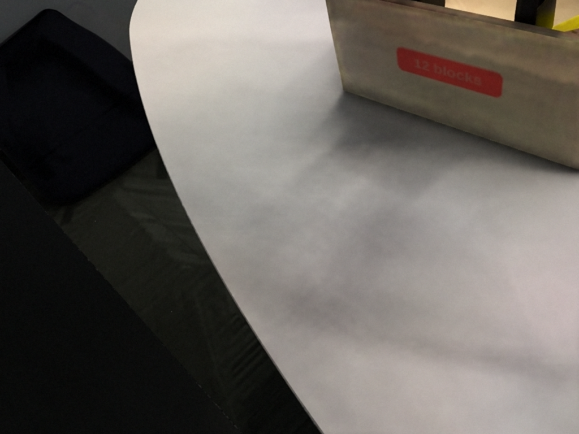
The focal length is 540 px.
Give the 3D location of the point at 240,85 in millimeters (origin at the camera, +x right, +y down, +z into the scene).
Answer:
(-30, -80, 327)

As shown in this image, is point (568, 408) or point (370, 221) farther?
point (370, 221)

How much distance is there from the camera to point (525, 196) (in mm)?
229

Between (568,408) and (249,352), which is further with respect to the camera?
(249,352)

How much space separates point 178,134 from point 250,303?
0.418ft

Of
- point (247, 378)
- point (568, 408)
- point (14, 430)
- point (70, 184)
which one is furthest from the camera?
point (70, 184)

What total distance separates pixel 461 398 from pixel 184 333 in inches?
38.36

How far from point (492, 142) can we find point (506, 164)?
16mm

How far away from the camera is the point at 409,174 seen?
252 mm

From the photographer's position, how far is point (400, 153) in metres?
0.261

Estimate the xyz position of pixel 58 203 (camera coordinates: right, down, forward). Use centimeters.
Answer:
(-62.2, -3.7, 145.3)

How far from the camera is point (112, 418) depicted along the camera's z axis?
0.102 meters

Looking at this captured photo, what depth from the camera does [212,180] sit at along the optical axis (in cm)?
28.0

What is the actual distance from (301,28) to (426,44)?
0.440 ft

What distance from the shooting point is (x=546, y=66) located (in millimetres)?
205

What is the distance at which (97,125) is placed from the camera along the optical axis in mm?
1369

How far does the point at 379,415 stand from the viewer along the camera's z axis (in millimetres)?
186

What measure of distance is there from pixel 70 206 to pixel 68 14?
52.6cm

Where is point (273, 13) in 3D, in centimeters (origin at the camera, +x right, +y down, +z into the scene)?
(-1.1, -14.0, 37.2)

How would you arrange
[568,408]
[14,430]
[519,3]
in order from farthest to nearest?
1. [519,3]
2. [568,408]
3. [14,430]

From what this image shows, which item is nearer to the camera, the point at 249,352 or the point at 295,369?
the point at 295,369

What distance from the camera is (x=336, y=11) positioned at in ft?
0.852

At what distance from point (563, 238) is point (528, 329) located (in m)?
0.043
